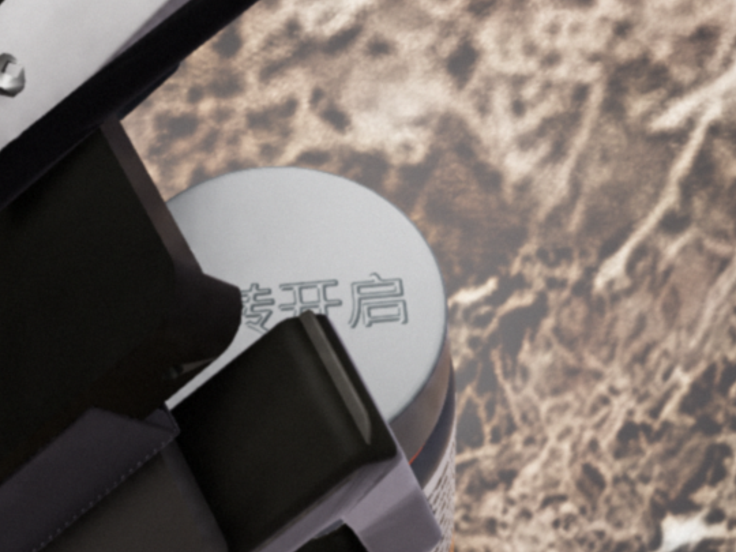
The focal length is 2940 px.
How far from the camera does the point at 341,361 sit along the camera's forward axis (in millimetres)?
328

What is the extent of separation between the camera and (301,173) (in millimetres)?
437

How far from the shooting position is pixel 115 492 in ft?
1.080

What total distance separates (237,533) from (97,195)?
4.1 cm

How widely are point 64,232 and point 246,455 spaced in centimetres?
3.3

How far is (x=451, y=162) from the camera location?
1.852 ft

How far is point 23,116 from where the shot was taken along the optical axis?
1.034 feet

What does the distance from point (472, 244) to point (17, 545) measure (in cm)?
23.7

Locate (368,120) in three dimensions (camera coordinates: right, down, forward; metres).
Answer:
(0.000, -0.030, 0.570)

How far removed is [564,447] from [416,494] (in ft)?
0.551

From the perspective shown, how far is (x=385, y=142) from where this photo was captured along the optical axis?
0.567 meters

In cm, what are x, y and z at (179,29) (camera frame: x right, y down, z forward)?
(-1.9, -2.4, 29.2)

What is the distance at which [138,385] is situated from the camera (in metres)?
0.313

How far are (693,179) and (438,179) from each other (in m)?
0.049

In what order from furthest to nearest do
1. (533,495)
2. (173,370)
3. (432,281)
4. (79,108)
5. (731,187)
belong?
(731,187)
(533,495)
(432,281)
(173,370)
(79,108)

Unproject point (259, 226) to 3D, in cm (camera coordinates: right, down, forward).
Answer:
(-1.6, -0.7, 43.3)

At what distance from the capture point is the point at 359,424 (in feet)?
1.057

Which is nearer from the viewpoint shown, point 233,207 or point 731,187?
point 233,207

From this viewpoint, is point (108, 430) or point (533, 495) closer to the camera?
point (108, 430)

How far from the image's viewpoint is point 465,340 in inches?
21.41

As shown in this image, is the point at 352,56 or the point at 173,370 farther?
the point at 352,56

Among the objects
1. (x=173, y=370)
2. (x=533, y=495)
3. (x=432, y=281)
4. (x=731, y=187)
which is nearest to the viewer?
(x=173, y=370)

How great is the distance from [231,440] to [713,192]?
0.812 feet
